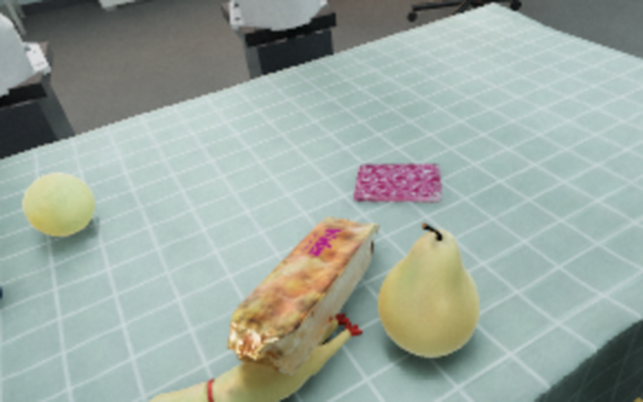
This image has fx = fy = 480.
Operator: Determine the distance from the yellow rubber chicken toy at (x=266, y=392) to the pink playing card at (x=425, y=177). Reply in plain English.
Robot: In the real scene, the yellow rubber chicken toy at (x=266, y=392) and the pink playing card at (x=425, y=177) are separated by 27.7 cm, point to point.
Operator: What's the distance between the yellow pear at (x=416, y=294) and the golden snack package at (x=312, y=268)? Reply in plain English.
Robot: The 3D distance between the yellow pear at (x=416, y=294) and the golden snack package at (x=312, y=268) comes to 7.5 cm.
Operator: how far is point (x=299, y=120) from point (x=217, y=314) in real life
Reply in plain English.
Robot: The Euclidean distance from point (x=217, y=314) to point (x=299, y=120) measures 31.2 cm.
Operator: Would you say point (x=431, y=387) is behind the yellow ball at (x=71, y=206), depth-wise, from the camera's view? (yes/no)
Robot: No.
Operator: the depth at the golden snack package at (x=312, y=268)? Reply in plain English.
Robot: Relative to the camera, the golden snack package at (x=312, y=268) sits at a depth of 34.2 cm.
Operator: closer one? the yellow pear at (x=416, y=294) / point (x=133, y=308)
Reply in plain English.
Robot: For the yellow pear at (x=416, y=294) versus point (x=133, y=308), closer to the camera is the yellow pear at (x=416, y=294).
